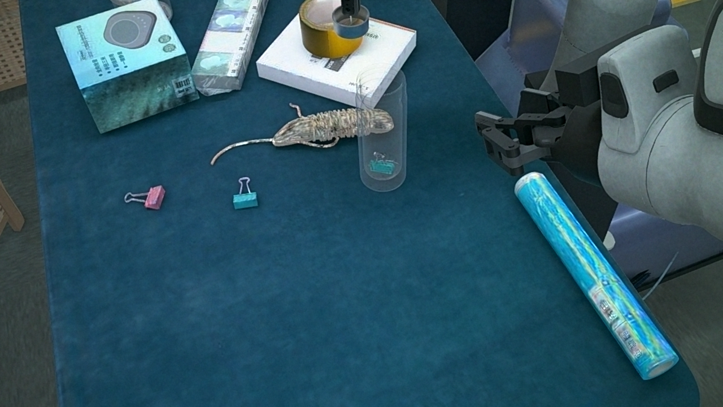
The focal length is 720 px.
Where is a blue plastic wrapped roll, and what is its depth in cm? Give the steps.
Position in the image: (593, 280)
Endpoints: (520, 178), (663, 372)
Span in pixels = √((663 - 520)² + (372 - 178)²) = 241 px
Physical span ≈ 29.9 cm
Distance = focal length · physical span / span in pixels = 720 · 29.9 / 241 = 89.3 cm
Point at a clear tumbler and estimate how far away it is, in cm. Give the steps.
Position in the image: (388, 157)
Endpoints: (356, 127), (406, 127)
Span in pixels = 406 - 356 = 50 px
Physical span ≈ 6.5 cm
Distance = focal length · physical span / span in pixels = 720 · 6.5 / 50 = 93.6 cm
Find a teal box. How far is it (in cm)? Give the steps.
Position in the image: (127, 47)
Endpoints: (109, 10), (148, 116)
Span in pixels = √((148 - 109)² + (116 - 10)²) = 113 px
Physical span ≈ 18.7 cm
Distance = focal length · physical span / span in pixels = 720 · 18.7 / 113 = 119.2 cm
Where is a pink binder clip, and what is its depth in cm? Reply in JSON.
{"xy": [156, 203], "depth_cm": 100.9}
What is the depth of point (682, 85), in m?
0.492
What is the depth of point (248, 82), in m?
1.177
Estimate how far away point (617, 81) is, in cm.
48.0
